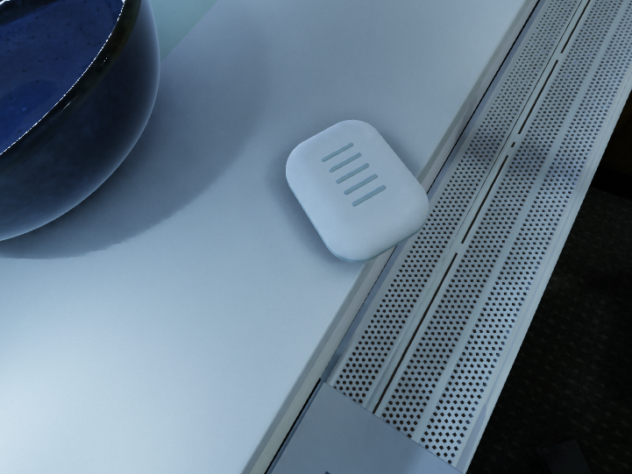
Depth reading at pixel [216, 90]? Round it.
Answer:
21 cm.
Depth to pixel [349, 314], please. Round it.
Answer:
28 cm.
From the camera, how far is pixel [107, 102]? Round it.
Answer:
14 cm.
